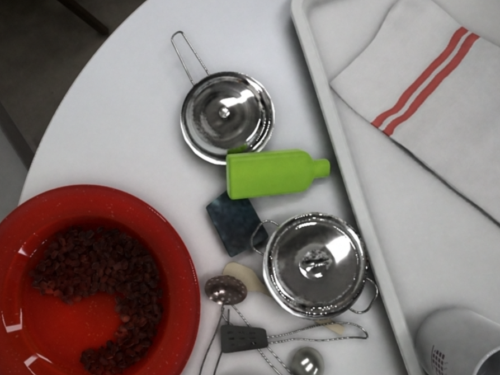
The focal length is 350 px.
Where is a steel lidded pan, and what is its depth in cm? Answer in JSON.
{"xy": [258, 148], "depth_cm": 36.3}
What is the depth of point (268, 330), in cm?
37.8
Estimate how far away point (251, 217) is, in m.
0.37
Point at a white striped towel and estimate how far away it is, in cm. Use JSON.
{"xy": [437, 64], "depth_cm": 37.0}
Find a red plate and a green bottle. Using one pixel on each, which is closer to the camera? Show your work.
Red plate: pixel (45, 361), depth ≈ 39.3 cm
Green bottle: pixel (273, 177), depth ≈ 35.2 cm
Comparison: 35.2 < 39.3
Answer: green bottle
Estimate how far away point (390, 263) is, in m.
0.36
